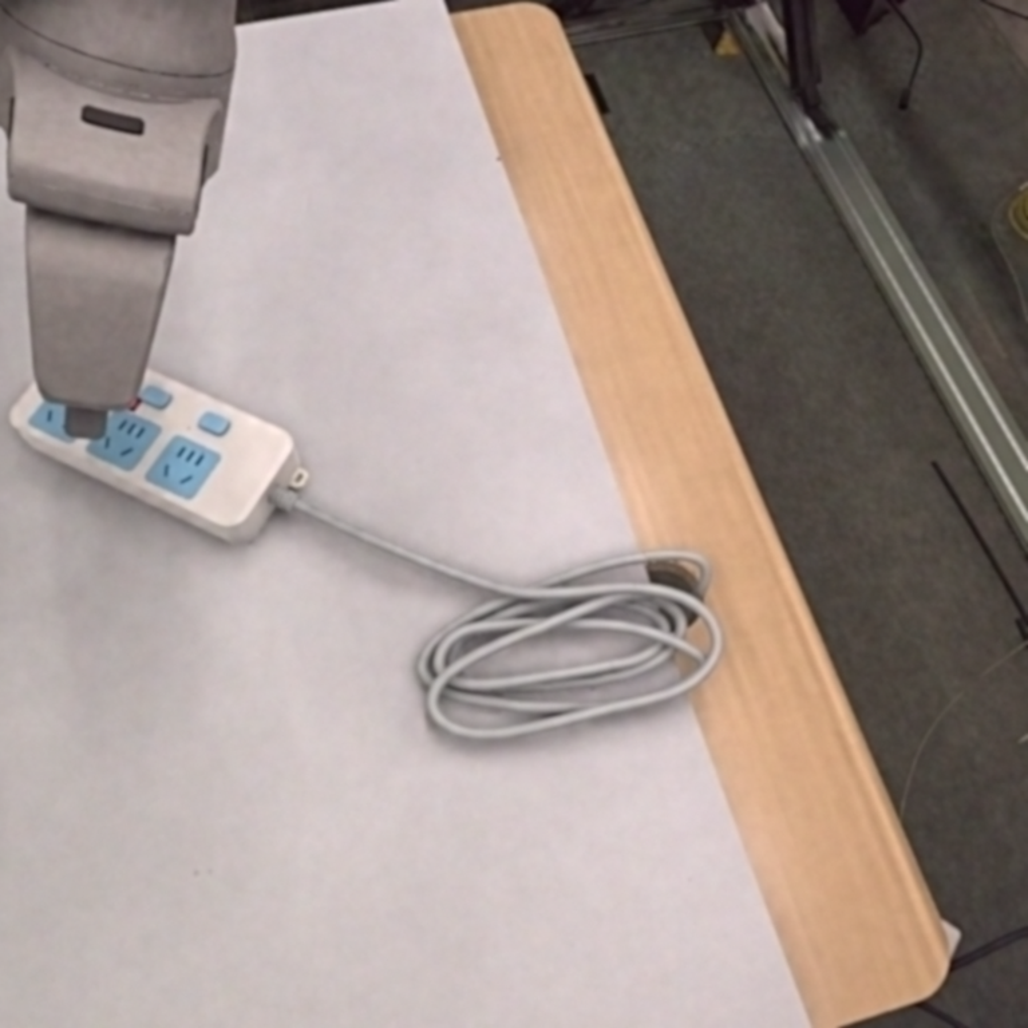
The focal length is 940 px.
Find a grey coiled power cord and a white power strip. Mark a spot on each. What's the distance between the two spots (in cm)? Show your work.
Grey coiled power cord: pixel (545, 594), depth ~ 54.2 cm
White power strip: pixel (193, 479), depth ~ 55.9 cm
Offset across the image ~ 21.9 cm
Depth offset = 55.9 - 54.2 = 1.7 cm
Straight-line distance = sqrt(offset across the image**2 + depth offset**2) = sqrt(21.9**2 + 1.7**2) = 22.0 cm
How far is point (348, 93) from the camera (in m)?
0.74
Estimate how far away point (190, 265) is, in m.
0.66
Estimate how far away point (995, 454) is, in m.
1.33
